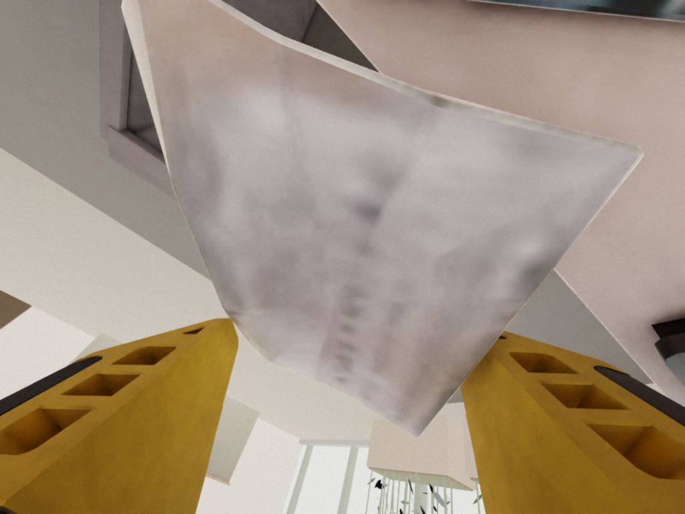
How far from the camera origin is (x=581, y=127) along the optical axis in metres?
0.102

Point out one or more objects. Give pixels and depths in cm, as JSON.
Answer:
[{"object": "curved pale grey sheet", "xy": [384, 281], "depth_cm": 6.2}]

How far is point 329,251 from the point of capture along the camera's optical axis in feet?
0.206

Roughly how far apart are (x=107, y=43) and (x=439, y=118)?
47.1cm

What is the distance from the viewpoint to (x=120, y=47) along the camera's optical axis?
0.316 m

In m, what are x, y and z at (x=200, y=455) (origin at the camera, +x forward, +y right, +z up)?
(0.073, -0.040, -0.056)

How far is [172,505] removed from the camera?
62 mm

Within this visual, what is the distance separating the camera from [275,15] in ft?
1.666

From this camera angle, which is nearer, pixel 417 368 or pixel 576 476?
pixel 576 476

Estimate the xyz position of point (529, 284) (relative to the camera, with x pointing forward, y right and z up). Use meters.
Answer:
(0.054, 0.039, -0.006)

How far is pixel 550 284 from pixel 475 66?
124.7 centimetres

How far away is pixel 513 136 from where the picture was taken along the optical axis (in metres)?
0.042

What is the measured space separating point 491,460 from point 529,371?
0.024 m

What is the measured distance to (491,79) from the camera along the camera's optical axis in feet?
0.328

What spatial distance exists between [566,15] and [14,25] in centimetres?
165.8

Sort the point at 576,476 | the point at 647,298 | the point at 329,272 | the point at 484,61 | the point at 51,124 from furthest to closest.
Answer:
the point at 51,124 → the point at 647,298 → the point at 484,61 → the point at 329,272 → the point at 576,476

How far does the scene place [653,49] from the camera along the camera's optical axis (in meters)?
0.084

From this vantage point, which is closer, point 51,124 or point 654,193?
point 654,193
